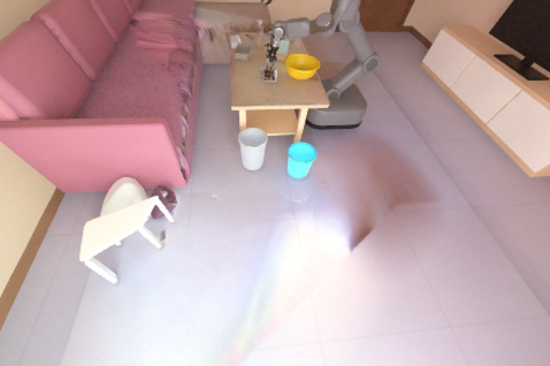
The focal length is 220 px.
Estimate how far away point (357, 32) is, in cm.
167.8
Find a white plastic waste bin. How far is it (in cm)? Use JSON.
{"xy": [250, 147], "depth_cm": 166.9}
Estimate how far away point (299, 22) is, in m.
1.439
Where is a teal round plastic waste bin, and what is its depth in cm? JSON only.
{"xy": [302, 157], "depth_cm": 192.4}
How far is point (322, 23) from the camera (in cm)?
136.2
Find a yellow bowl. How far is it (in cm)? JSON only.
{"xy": [304, 61], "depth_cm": 186.2}
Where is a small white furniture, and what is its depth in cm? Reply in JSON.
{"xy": [117, 225], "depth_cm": 123.6}
